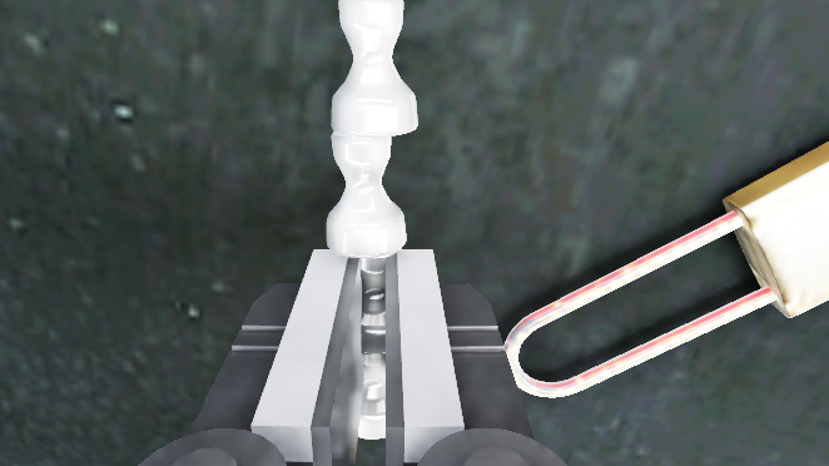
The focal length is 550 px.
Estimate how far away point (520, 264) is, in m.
0.147
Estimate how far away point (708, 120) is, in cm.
13.2
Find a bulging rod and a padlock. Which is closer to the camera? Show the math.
Bulging rod: at (376, 224), depth ≈ 7.0 cm
Padlock: at (818, 213), depth ≈ 12.8 cm
Comparison: 7.0 < 12.8
Closer: bulging rod
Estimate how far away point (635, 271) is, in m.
0.139
